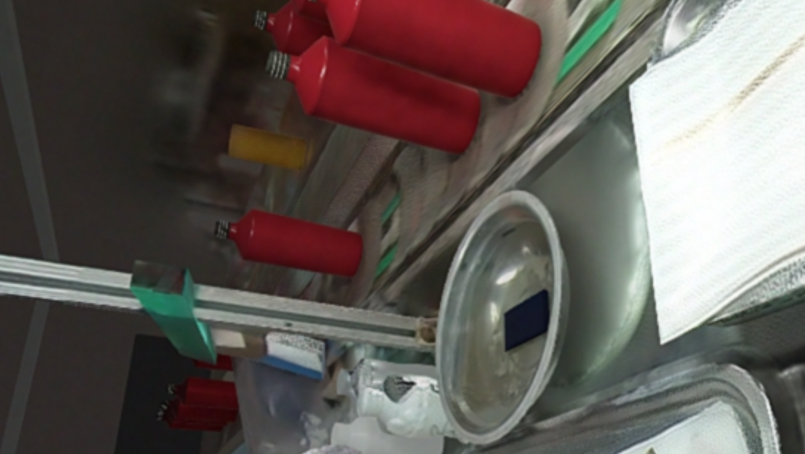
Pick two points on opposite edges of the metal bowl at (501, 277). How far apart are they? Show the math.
True span ~ 20.1 cm
Edge pixels: (478, 443), (528, 192)
Span in pixels = sqrt((528 - 478)**2 + (443 - 192)**2) = 256 px
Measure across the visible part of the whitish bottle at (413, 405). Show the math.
True span ~ 5.6 cm
Edge pixels: (410, 437), (417, 375)
Span in pixels = sqrt((417 - 410)**2 + (437 - 375)**2) = 62 px
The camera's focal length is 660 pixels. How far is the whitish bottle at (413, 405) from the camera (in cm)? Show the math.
Depth = focal length * true span / span in pixels = 660 * 5.6 / 62 = 59.6 cm
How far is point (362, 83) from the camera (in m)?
0.637
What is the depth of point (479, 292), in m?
0.620
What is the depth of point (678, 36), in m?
0.381
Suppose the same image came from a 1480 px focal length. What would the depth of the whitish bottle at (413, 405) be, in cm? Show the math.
Depth = focal length * true span / span in pixels = 1480 * 5.6 / 62 = 133.7 cm
